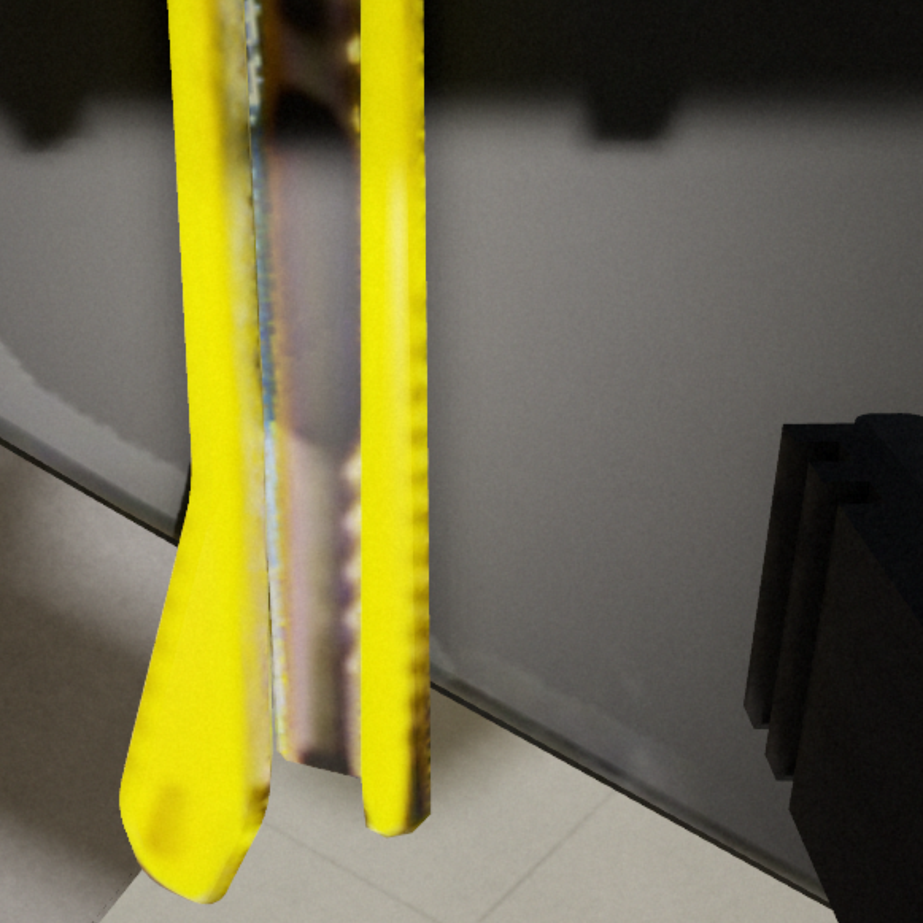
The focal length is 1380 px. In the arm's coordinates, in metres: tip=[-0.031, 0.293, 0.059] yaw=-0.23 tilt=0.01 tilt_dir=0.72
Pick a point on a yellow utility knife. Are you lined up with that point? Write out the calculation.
Yellow utility knife: pixel (302, 474)
Spot straight below the gripper: (346, 245)
Error right in the picture ≈ -0.003 m
Error up in the picture ≈ -0.021 m
Picture right, in the arm's axes = (cos(yaw), sin(yaw)) = (cos(-0.23), sin(-0.23)) = (0.974, -0.228)
Picture up, in the arm's axes = (-sin(yaw), cos(yaw)) = (0.228, 0.974)
Move = error right · picture right + error up · picture up = -0.003 · (0.974, -0.228) + (-0.021) · (0.228, 0.974) = (-0.008, -0.020) m
Goal = tip + move = (-0.031, 0.293) + (-0.008, -0.020) = (-0.039, 0.273) m
Length of the move = √((-0.008)² + (-0.020)²) = 0.022 m
Lined up (within 0.02 m)? 0.022 ≥ 0.02, so no
